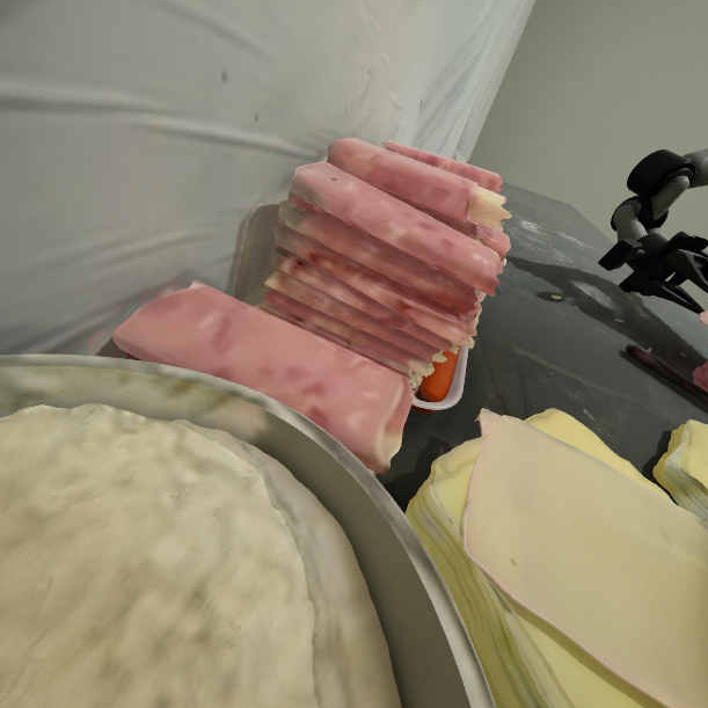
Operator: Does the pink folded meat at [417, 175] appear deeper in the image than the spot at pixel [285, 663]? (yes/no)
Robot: Yes
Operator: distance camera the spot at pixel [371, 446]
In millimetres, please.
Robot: 118
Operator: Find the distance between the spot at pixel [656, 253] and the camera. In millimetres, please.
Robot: 468
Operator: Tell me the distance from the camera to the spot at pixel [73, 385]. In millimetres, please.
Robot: 83
